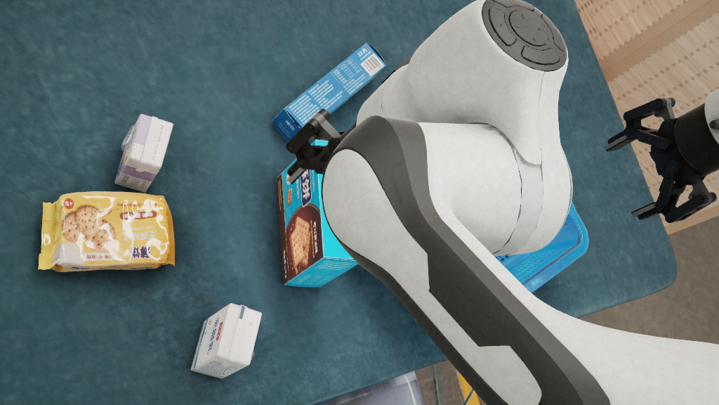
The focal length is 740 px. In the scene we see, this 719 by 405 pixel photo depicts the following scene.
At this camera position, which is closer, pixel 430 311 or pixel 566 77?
pixel 430 311

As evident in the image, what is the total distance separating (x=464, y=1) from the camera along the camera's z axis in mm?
1391

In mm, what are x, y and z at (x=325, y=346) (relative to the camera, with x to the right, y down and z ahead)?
(-47, 197, 1010)

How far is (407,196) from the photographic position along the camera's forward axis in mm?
439

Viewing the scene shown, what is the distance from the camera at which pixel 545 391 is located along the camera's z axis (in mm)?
369

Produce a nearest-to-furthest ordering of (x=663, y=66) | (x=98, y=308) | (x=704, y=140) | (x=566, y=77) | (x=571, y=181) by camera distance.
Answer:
(x=571, y=181), (x=704, y=140), (x=98, y=308), (x=566, y=77), (x=663, y=66)

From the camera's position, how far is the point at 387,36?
126.8 cm

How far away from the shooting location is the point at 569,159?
137.4 centimetres

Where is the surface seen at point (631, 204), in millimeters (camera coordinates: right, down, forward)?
(520, 3, 1413)

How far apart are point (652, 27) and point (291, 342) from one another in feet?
4.294

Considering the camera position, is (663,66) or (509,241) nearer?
(509,241)

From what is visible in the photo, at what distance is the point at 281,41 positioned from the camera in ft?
3.799

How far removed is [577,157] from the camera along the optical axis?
138.7cm

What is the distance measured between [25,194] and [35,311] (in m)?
0.144

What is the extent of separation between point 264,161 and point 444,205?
65.5 centimetres

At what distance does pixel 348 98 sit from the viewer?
117.3 centimetres

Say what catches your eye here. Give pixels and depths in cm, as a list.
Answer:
- yellow snack pack (88, 215): 86.9 cm
- white drink carton (234, 352): 83.8 cm
- dark blue snack box (309, 103): 107.9 cm

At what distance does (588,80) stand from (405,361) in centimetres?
74.6
